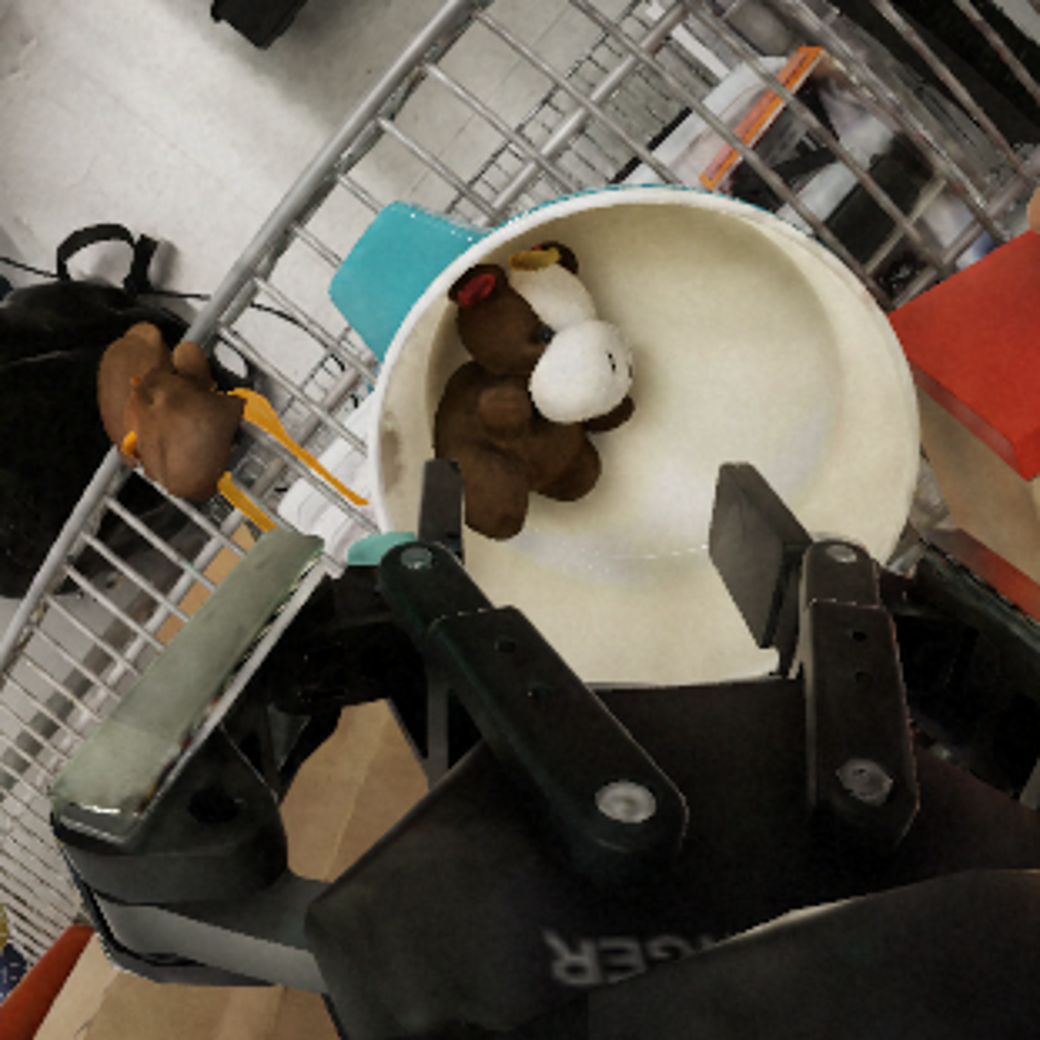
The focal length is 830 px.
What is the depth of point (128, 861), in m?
0.068
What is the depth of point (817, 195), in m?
0.525
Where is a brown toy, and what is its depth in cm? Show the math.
Location: (536, 336)
Opposite edges: (431, 429), (628, 341)
Apparent span = √((628 - 431)² + (429 - 341)²) = 216 px
Actual span ≈ 5.4 cm
Depth = focal length × actual span / apparent span = 830 × 5.4 / 216 = 20.8 cm
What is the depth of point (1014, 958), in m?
0.033
